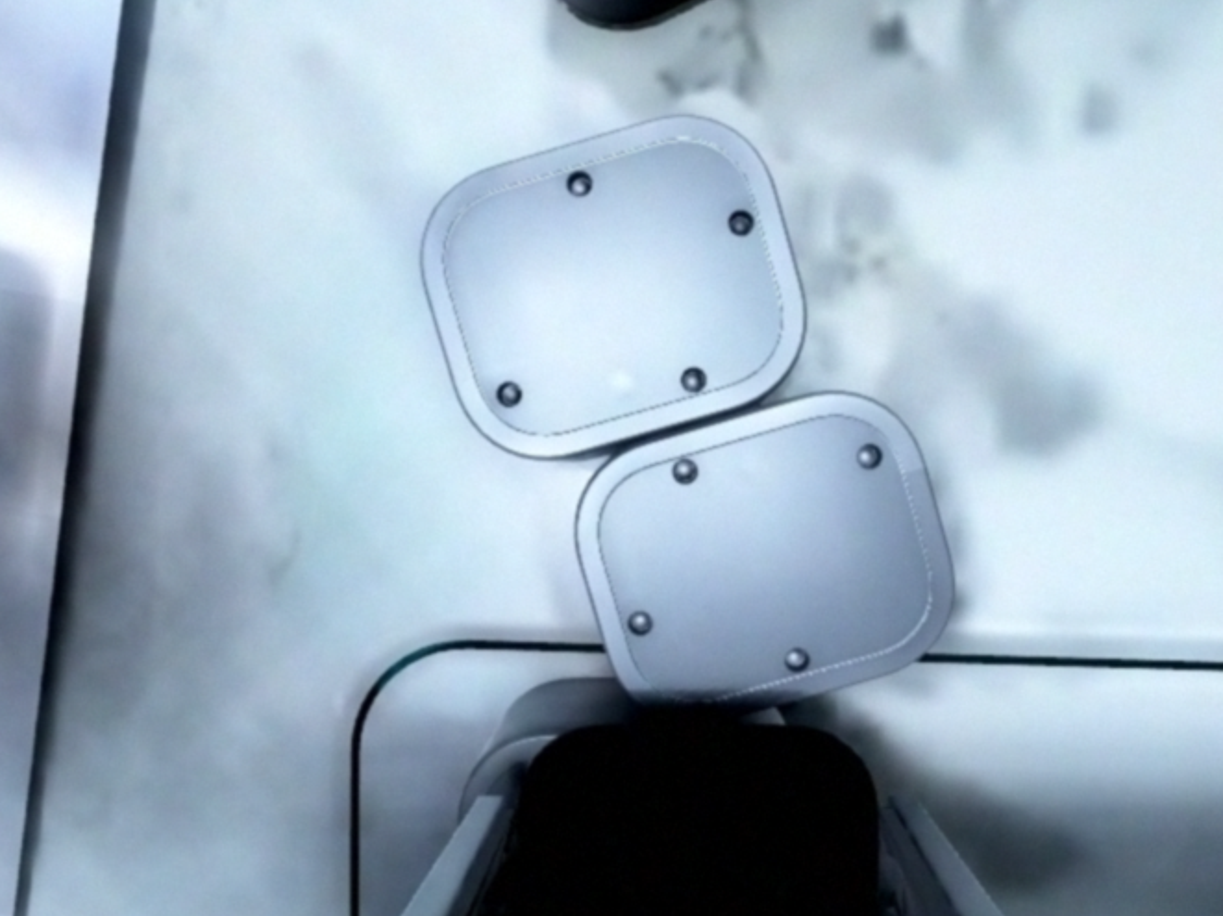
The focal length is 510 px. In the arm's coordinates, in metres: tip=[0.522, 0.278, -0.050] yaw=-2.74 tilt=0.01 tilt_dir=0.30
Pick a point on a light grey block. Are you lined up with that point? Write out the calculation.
Light grey block: pixel (639, 239)
Where the gripper would land: (695, 814)
Offset right in the image: about -0.010 m
Offset up in the image: about 0.098 m
Image right, in the arm's axes = (cos(yaw), sin(yaw)) = (cos(-2.74), sin(-2.74)) = (-0.920, -0.391)
Image up, in the arm's axes = (-sin(yaw), cos(yaw)) = (0.391, -0.920)
Move = offset right * image right + offset up * image up = -0.010 * (-0.920, -0.391) + 0.098 * (0.391, -0.920) = (0.048, -0.086) m
Target = tip + move = (0.522, 0.278) + (0.048, -0.086) = (0.570, 0.192) m
Length of the move = sqrt(0.048^2 + (-0.086)^2) = 0.098 m
Lined up (within 0.02 m)? 0.098 >= 0.02, so no
